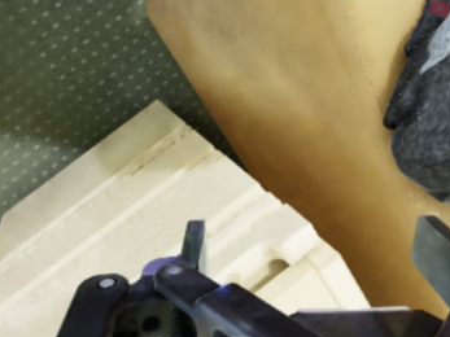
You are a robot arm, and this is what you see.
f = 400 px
The distance separating the drawer seen at column 77, row 250 from the fingertips is 354 mm.
The distance separating the surface at column 219, row 60 from the fingertips is 387 mm.
